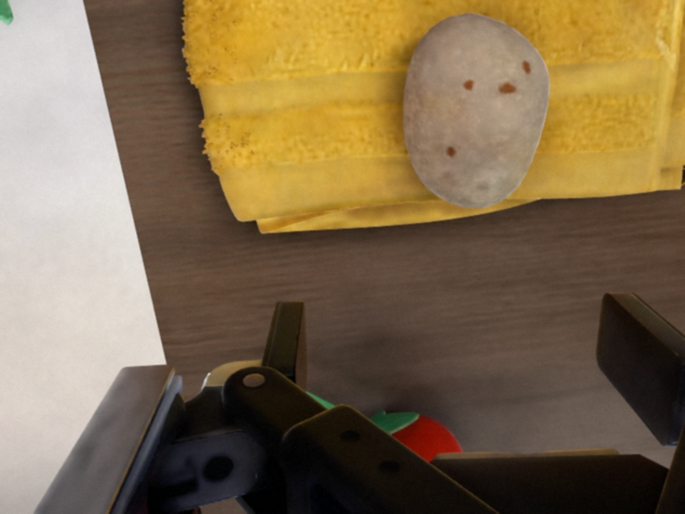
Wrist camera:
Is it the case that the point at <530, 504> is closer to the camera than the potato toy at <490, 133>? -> yes
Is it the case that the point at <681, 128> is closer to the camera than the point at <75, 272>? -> yes
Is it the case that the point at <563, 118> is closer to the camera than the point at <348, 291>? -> yes
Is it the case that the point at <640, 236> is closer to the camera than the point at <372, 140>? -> no
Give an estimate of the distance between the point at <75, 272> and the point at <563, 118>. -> 965 millimetres
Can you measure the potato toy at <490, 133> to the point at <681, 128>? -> 90 millimetres
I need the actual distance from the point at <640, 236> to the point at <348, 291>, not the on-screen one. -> 117 millimetres
